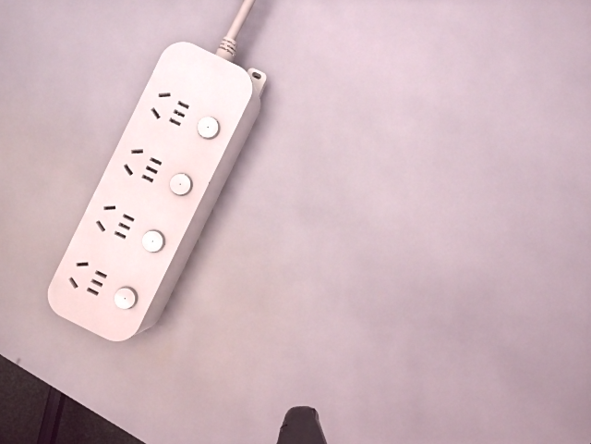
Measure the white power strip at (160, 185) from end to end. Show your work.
Physical span ~ 22.0 cm
Edges: (90, 330), (232, 38)
Span in pixels = sqrt((232 - 90)**2 + (330 - 38)**2) = 325 px
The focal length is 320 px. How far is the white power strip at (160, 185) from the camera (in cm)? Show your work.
Distance from the camera = focal length * physical span / span in pixels = 320 * 22.0 / 325 = 21.7 cm
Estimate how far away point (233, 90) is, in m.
0.213
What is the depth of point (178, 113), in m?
0.216
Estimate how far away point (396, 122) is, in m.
0.242
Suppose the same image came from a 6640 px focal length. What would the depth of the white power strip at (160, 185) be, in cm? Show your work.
Distance from the camera = focal length * physical span / span in pixels = 6640 * 22.0 / 325 = 449.5 cm
